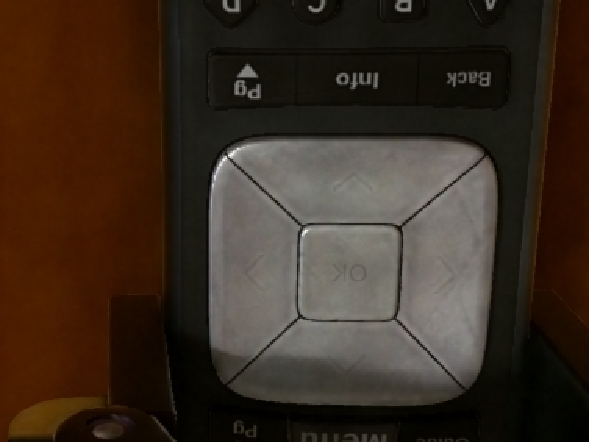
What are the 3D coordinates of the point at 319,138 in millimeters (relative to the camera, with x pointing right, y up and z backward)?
(3, 10, -145)

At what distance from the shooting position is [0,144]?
0.180 meters

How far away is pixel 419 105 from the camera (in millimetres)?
146

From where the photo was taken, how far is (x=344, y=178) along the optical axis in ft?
0.483

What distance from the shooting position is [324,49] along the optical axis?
0.470 feet

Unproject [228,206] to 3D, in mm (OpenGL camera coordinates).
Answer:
(-8, 2, -148)

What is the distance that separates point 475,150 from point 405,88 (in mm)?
11

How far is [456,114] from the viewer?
14.7 centimetres

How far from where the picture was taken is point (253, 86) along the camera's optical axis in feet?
0.470

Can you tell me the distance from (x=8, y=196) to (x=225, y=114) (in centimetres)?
5.2

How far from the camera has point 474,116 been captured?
14.7 centimetres

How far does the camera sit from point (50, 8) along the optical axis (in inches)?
6.89

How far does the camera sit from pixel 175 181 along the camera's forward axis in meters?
0.150

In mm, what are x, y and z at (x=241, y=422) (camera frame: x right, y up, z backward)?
(-7, -26, -157)
